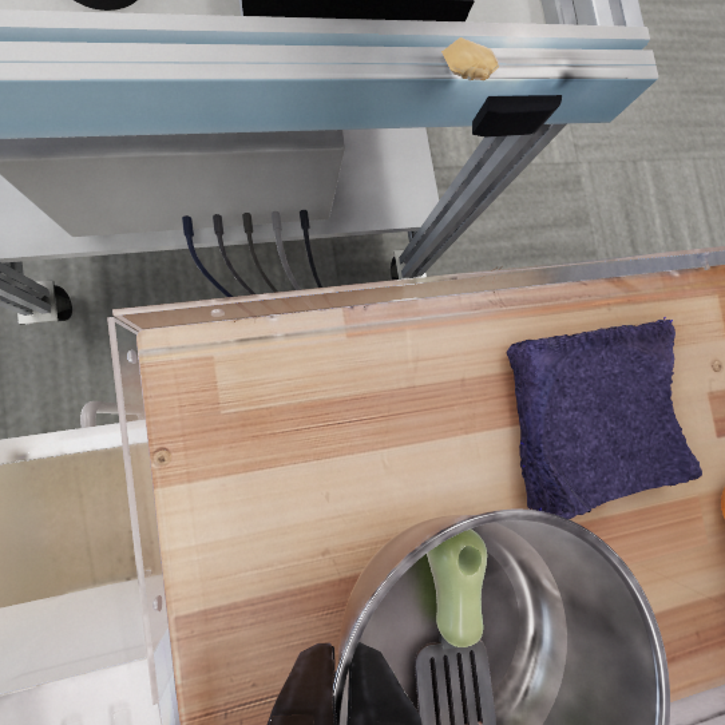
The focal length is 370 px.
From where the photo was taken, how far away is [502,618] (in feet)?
0.534

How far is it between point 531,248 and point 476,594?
2.842ft

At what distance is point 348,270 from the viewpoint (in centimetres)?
76.3

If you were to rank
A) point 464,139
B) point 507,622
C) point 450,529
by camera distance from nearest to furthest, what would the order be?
1. point 450,529
2. point 507,622
3. point 464,139

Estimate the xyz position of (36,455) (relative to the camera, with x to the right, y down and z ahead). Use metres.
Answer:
(-0.212, 0.060, 0.224)

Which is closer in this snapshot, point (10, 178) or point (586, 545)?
point (586, 545)

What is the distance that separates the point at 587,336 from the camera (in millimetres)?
212

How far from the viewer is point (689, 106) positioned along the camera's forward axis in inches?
40.46

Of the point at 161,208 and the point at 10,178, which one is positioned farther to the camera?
the point at 161,208

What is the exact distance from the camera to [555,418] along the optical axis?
19.8cm

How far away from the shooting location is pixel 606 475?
0.656ft

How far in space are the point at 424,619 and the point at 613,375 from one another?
0.537 feet

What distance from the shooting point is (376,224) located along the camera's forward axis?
579 mm

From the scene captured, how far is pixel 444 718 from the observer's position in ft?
0.469

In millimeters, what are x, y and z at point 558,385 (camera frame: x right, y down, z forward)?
(104, 13, 202)

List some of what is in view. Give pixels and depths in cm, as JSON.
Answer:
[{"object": "white panel", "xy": [71, 439], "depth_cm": 23.0}, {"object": "purple cloth", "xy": [585, 400], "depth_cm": 20.5}, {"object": "spatula", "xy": [466, 566], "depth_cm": 14.5}]

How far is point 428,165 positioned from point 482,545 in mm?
610

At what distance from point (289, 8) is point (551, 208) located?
828mm
